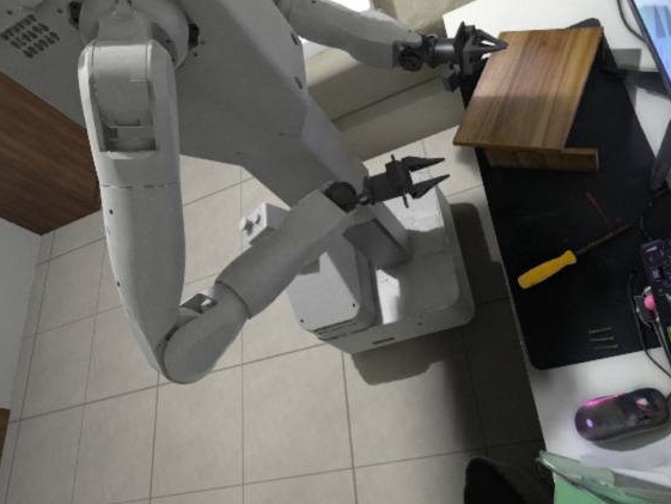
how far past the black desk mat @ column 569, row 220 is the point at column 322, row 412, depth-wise Approx. 0.903 m.
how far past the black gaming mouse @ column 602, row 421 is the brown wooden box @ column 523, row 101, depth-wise Approx. 0.211 m.
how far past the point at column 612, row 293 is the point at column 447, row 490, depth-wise Approx. 0.694 m.
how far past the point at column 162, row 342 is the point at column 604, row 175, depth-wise Approx. 0.162 m.
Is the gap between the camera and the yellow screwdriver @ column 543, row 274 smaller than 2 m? Yep.
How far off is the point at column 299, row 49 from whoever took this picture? Approx. 1.065 m.
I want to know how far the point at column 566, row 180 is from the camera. Approx. 1.040 m.
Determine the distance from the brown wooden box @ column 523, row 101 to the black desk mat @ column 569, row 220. Approx. 0.248 m.
